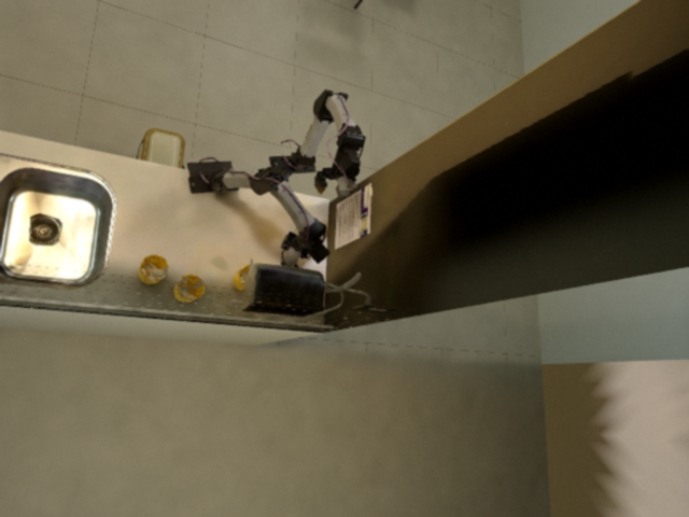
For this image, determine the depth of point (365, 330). 3.37m
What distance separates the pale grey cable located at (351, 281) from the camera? 1.81m
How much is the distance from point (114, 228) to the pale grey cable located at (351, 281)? 0.90m
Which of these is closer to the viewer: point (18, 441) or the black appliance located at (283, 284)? the black appliance located at (283, 284)
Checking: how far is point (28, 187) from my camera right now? 1.95m
